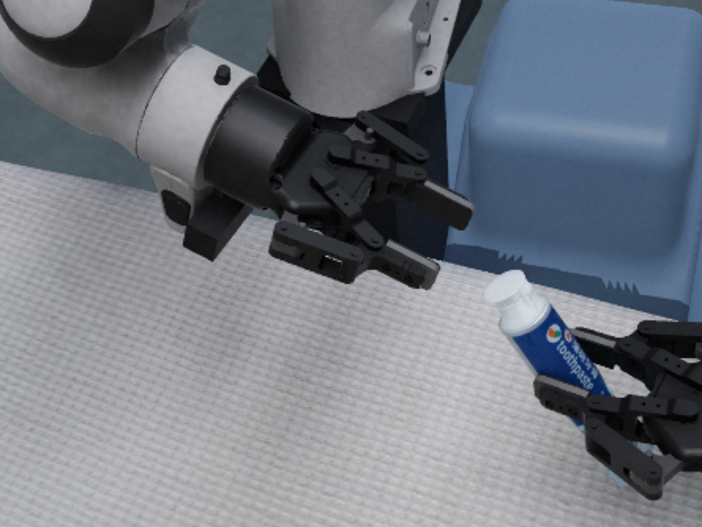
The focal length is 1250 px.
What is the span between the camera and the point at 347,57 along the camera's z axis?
1160 millimetres

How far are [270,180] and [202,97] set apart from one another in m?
0.070

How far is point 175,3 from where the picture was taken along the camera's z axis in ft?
2.553

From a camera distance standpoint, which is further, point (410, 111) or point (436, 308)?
point (410, 111)

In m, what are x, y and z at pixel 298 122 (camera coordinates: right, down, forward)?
(-0.034, -0.093, 0.813)

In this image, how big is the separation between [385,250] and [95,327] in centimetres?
38.3

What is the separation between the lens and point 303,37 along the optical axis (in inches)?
45.66

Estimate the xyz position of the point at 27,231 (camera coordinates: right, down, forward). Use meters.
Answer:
(-0.305, -0.030, 1.162)

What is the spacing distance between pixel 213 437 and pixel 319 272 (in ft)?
0.875

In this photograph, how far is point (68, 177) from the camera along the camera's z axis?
120.0cm

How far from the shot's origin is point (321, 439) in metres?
1.002

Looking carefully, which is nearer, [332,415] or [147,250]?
[332,415]

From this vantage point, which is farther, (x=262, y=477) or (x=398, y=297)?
(x=398, y=297)

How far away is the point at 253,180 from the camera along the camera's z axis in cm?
81.0

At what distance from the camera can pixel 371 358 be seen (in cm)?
104.2

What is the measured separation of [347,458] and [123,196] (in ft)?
1.172

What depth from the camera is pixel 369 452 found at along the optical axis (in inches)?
39.04

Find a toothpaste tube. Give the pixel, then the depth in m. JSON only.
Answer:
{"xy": [545, 349], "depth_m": 0.830}
